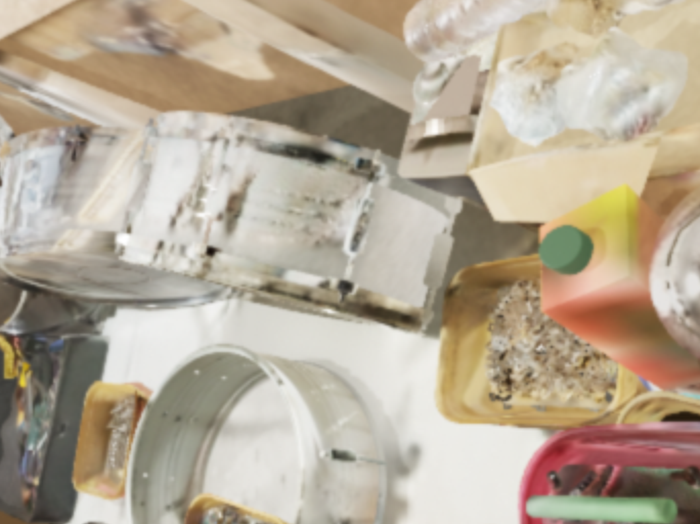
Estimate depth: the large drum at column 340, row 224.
76.8cm
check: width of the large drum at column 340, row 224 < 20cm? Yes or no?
yes
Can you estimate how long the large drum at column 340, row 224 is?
33.6cm
